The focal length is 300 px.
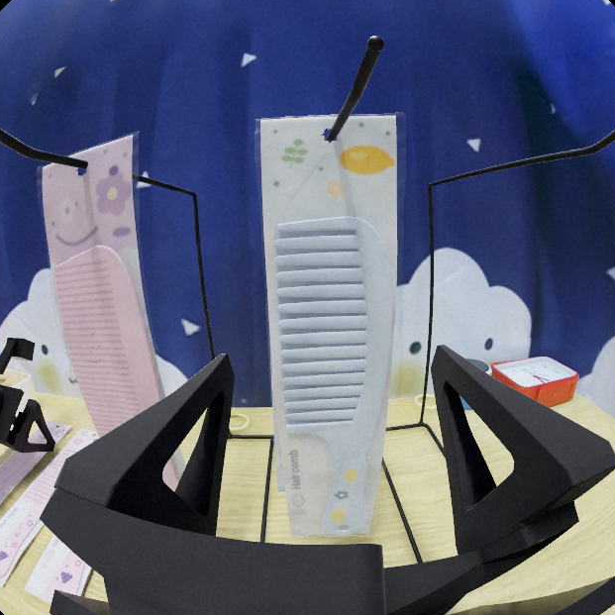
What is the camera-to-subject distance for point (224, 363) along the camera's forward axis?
0.360ft

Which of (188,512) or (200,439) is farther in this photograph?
(200,439)

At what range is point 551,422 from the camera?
5.0cm

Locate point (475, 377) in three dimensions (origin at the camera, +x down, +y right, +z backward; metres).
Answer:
(0.021, 0.050, -0.078)

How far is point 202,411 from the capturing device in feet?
0.287

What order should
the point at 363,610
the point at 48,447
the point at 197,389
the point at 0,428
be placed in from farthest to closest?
the point at 48,447 → the point at 0,428 → the point at 197,389 → the point at 363,610

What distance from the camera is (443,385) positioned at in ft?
0.328

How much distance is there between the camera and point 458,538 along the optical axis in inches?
2.88

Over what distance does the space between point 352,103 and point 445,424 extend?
0.115 meters

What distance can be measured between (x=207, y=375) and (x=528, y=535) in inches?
4.14

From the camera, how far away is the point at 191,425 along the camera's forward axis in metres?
0.080

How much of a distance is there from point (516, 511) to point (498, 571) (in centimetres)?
3.5

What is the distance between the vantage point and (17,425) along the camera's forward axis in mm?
201

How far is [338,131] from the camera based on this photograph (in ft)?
0.347

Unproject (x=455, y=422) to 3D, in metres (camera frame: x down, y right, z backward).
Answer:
(0.041, 0.053, -0.092)

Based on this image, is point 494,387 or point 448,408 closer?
point 494,387

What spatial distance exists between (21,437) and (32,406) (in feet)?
0.140
